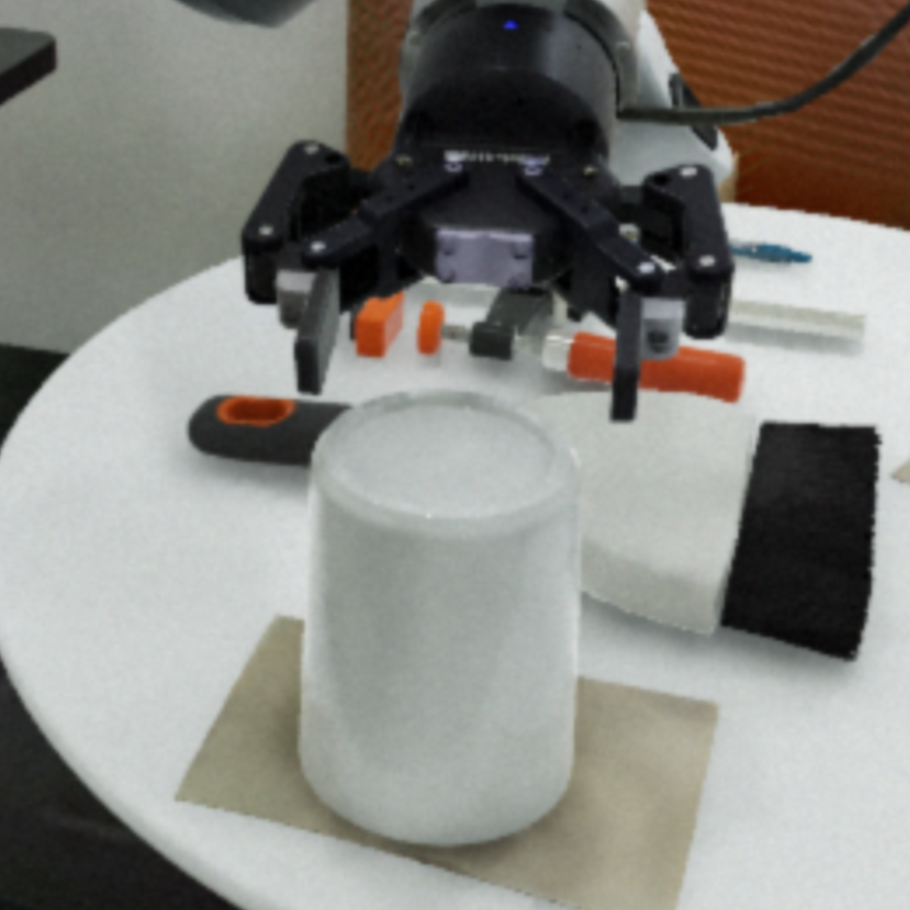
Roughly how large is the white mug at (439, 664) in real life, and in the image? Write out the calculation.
True size ≈ 14.5 cm
Opposite edges: (432, 843), (451, 388)
Size in the image = √((451 - 432)² + (843 - 388)²) = 455 px
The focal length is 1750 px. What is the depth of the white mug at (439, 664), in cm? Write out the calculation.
Distance = focal length × true size / size in the image = 1750 × 14.5 / 455 = 55.8 cm
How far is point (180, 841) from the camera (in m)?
0.564
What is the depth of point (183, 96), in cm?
204.2
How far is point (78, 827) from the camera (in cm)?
161.7
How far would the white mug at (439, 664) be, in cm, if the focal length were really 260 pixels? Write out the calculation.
Distance = focal length × true size / size in the image = 260 × 14.5 / 455 = 8.3 cm
